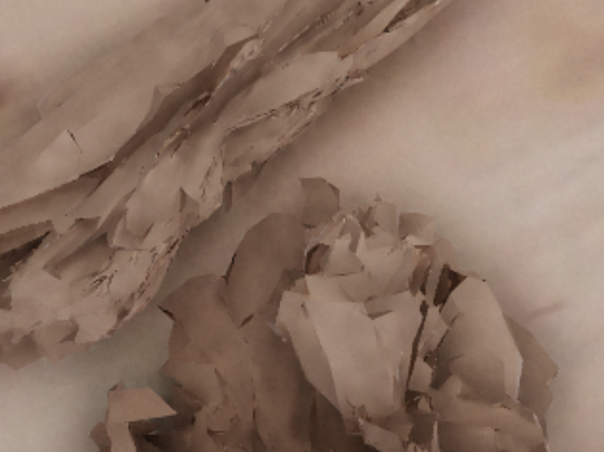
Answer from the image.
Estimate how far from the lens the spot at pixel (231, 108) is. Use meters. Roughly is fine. The camera is 0.10 meters from the spot at pixel (231, 108).
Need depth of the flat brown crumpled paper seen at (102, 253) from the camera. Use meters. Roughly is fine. Somewhere near 0.10 meters.
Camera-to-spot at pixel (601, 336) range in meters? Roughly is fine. It's roughly 0.12 meters from the lens.
